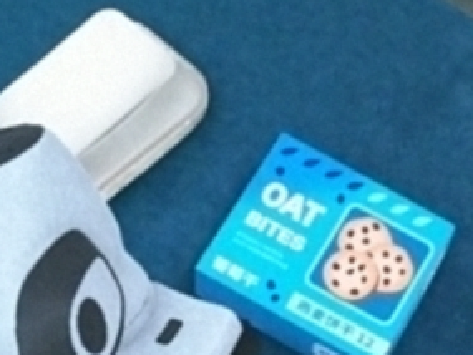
Q1. Measure the width of the blue cookie box seen at (x=355, y=274) from the image. Report lengths in m.
A1. 0.16

